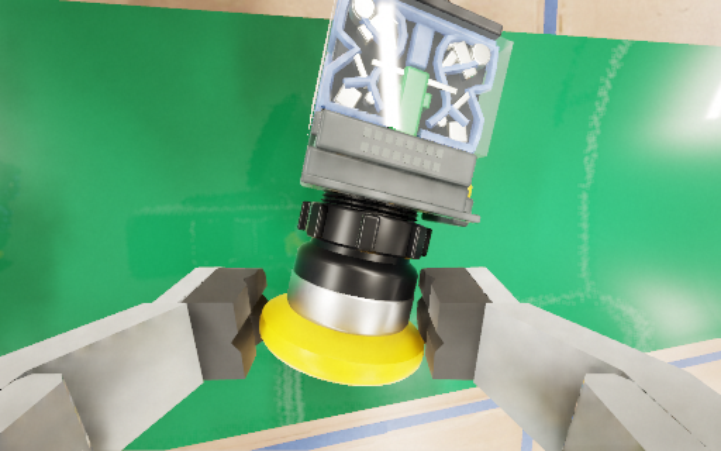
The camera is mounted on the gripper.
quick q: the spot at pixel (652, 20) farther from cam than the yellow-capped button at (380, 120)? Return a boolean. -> True
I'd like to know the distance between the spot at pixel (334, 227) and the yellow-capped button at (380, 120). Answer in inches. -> It's about 0.9 inches.
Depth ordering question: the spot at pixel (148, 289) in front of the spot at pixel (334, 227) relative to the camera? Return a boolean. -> False
